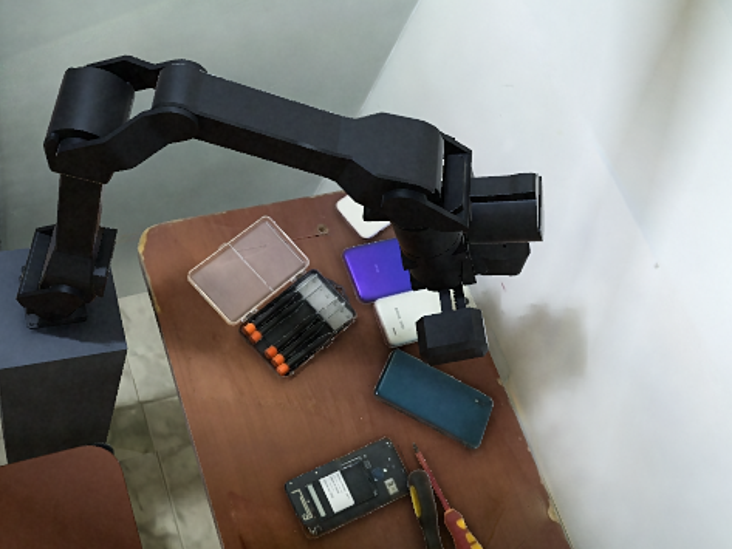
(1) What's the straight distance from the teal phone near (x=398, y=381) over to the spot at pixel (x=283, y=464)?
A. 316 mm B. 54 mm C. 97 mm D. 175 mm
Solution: D.
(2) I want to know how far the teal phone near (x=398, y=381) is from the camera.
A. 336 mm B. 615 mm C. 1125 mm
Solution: C.
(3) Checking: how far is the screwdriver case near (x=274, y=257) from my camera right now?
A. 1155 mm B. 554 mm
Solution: A.
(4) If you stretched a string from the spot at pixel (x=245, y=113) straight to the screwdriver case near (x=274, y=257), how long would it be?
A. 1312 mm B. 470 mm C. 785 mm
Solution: B.
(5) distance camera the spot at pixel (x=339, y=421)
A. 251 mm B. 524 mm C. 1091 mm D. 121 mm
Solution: C.
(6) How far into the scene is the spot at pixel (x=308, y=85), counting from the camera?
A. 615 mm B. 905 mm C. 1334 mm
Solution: C.
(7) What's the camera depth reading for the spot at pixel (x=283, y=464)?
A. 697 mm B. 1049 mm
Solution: B.
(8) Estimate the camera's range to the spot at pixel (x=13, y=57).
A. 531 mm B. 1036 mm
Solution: B.
